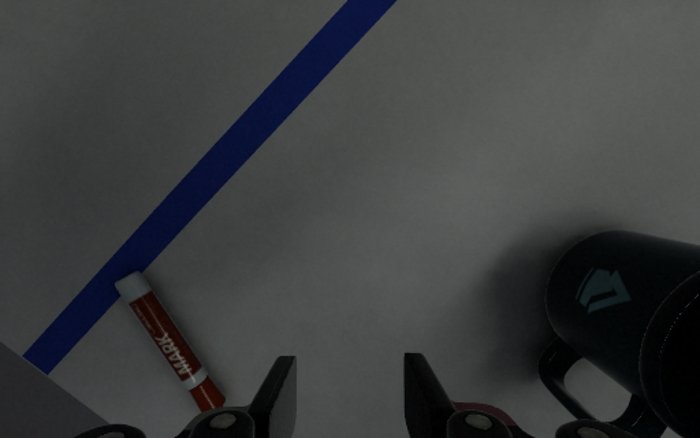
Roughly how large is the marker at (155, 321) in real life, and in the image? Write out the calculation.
Physical span ≈ 9.0 cm
Edges: (125, 276), (198, 384)
Span in pixels = √((198 - 125)² + (384 - 276)²) = 130 px
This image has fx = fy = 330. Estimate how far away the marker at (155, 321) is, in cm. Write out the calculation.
Distance = focal length × physical span / span in pixels = 330 × 9.0 / 130 = 22.8 cm
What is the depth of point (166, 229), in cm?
23.3
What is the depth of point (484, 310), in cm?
25.1
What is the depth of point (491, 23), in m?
0.221
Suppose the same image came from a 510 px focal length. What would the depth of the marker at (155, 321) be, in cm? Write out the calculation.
Distance = focal length × physical span / span in pixels = 510 × 9.0 / 130 = 35.3 cm
